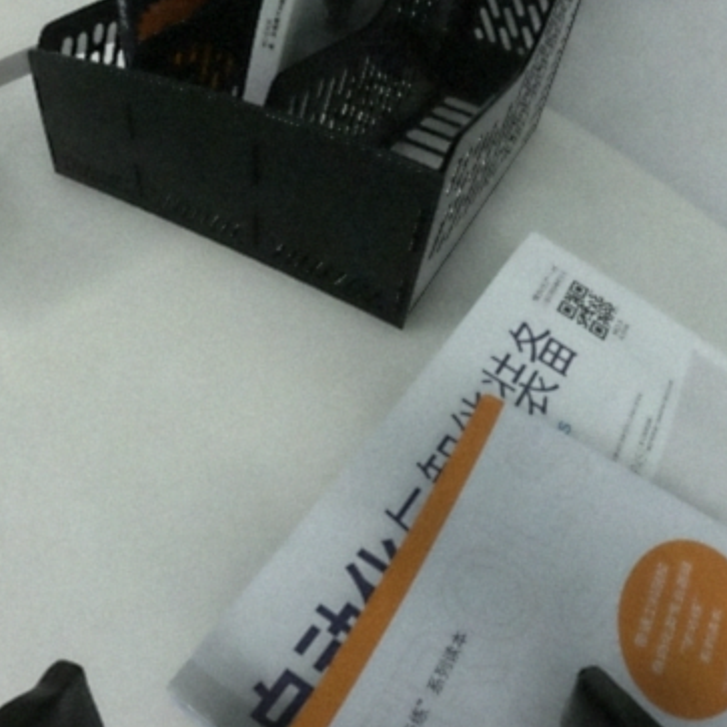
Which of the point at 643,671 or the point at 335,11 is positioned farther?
the point at 335,11

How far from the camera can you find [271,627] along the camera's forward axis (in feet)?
0.413

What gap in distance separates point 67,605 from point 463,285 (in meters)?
0.239

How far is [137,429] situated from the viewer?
223mm

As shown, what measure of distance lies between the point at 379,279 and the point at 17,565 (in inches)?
7.65

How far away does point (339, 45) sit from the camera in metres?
0.244

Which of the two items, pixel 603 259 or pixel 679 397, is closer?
pixel 679 397

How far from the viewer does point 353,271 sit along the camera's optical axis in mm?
258

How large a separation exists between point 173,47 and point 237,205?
0.310 feet

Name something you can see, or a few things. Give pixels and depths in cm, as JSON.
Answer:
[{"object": "black book stand", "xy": [107, 121], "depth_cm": 26.1}]

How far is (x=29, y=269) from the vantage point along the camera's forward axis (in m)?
0.269

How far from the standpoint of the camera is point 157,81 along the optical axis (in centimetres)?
22.6

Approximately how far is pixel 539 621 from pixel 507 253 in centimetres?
23.7

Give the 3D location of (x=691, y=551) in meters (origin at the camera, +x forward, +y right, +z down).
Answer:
(0.133, 0.091, 0.051)

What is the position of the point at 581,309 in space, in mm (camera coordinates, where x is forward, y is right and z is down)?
(207, 83, -21)

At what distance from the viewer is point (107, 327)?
0.252m

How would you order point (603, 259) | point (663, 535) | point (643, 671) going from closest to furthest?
point (643, 671) → point (663, 535) → point (603, 259)

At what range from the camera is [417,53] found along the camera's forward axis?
1.115 ft
